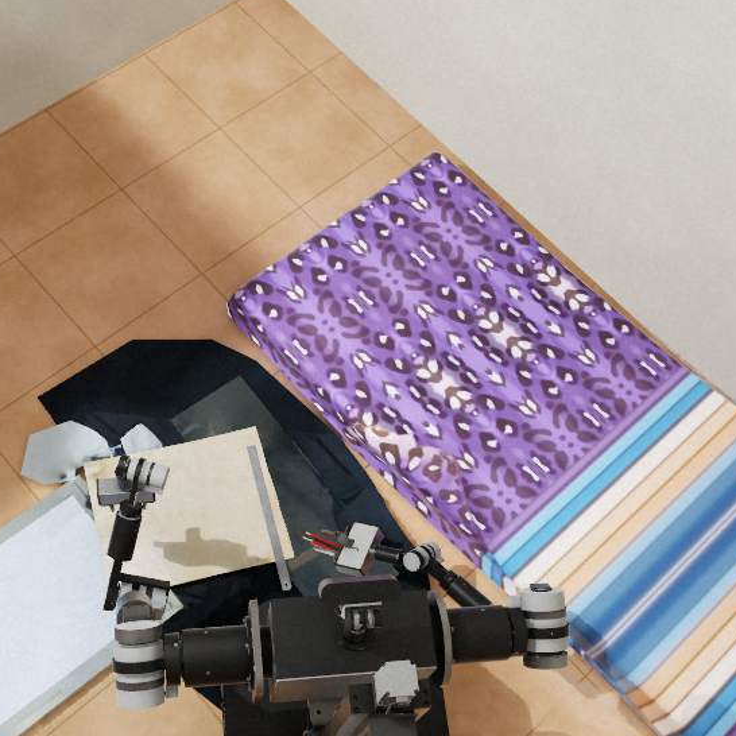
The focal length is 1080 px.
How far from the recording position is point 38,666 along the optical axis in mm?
2747

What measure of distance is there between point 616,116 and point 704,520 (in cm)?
116.6

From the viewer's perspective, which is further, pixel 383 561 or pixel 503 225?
pixel 503 225

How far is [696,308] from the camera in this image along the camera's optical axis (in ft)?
10.776

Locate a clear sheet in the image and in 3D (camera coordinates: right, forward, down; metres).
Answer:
(215,418), at (-0.452, 3.159, 0.149)

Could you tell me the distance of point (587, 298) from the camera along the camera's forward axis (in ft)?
11.042

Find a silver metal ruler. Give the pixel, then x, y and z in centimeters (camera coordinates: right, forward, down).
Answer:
[256,472], at (-32.1, 309.3, 30.2)

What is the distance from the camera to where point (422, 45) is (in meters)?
3.524

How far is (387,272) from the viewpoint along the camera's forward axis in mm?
3308

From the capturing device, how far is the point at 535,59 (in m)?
3.174

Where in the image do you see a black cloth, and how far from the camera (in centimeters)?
(201, 370), 323.1 centimeters

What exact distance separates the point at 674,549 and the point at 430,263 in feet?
3.628

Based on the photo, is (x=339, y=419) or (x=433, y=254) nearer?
(x=339, y=419)

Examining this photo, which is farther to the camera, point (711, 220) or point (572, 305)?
point (572, 305)

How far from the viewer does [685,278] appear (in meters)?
3.244

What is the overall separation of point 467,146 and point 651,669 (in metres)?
1.789

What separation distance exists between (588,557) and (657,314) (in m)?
0.885

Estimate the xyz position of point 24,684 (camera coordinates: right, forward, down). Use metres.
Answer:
(-0.882, 2.722, 0.813)

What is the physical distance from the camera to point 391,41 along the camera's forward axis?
3.634m

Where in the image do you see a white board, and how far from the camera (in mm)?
(26,651), 2758 mm

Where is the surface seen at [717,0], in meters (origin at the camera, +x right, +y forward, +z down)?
(0.829, 2.600, -0.872)

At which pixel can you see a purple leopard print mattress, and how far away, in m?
(663, 481), 3.111 m
